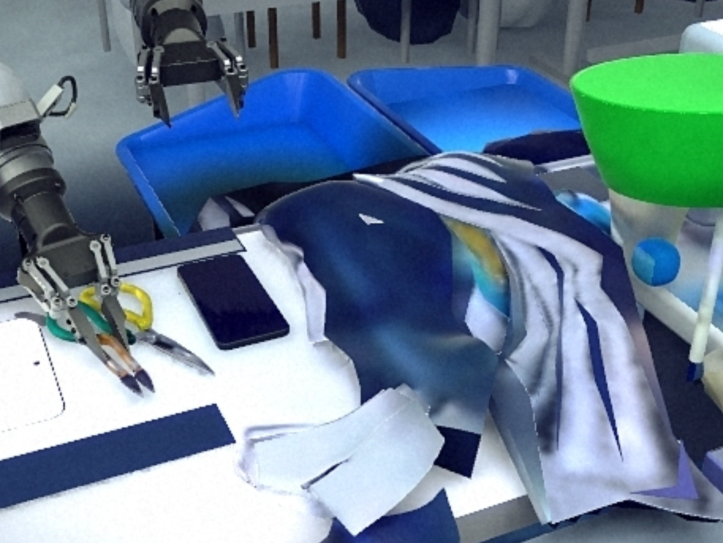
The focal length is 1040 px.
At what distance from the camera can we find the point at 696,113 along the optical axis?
2.752ft

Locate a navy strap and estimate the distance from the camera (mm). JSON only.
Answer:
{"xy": [49, 466], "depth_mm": 856}

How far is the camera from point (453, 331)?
0.978 metres

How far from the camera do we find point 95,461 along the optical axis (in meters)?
0.861

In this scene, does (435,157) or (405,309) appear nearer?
(405,309)

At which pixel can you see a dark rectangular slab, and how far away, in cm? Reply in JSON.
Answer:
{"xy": [249, 306], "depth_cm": 105.2}

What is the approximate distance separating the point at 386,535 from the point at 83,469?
0.258 metres

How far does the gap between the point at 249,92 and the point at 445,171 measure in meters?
0.851

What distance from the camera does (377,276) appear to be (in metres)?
1.063

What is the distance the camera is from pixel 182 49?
1.021m

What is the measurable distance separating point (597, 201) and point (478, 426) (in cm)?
52.0

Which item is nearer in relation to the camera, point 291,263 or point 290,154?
point 291,263

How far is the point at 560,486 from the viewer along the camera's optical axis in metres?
0.801

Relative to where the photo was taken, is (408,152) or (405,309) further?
(408,152)

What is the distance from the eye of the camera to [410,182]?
1237 millimetres

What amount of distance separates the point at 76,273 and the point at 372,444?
1.099ft

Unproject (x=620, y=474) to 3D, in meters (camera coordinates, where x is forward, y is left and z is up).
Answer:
(0.815, -0.202, -0.158)

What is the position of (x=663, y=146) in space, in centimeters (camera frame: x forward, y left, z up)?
(86.8, -25.1, 10.4)

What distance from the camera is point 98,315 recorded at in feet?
3.402
